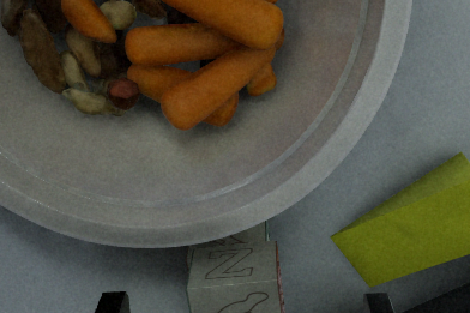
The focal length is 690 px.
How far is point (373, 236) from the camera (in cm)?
27.3
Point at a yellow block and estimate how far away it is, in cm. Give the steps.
Pixel: (434, 233)
Opposite edges: (396, 193), (442, 263)
Span in pixels = √((442 - 396)² + (263 - 193)²) = 84 px
Physical span ≈ 3.3 cm
Distance = focal length · physical span / span in pixels = 690 · 3.3 / 84 = 27.1 cm
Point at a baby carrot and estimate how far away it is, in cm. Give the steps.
Pixel: (175, 104)
Opposite edges: (207, 64), (231, 97)
Span in pixels = √((231 - 207)² + (97 - 64)²) = 41 px
Physical span ≈ 1.3 cm
Distance = focal length · physical span / span in pixels = 690 · 1.3 / 41 = 21.9 cm
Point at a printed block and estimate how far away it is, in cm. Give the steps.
Pixel: (245, 307)
Opposite edges: (188, 307), (282, 297)
Span in pixels = √((282 - 188)² + (307 - 297)²) = 95 px
Physical span ≈ 3.1 cm
Distance = focal length · physical span / span in pixels = 690 · 3.1 / 95 = 22.5 cm
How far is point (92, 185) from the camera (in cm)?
22.8
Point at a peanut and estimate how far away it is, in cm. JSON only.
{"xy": [121, 16], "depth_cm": 23.2}
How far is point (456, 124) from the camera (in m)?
0.260
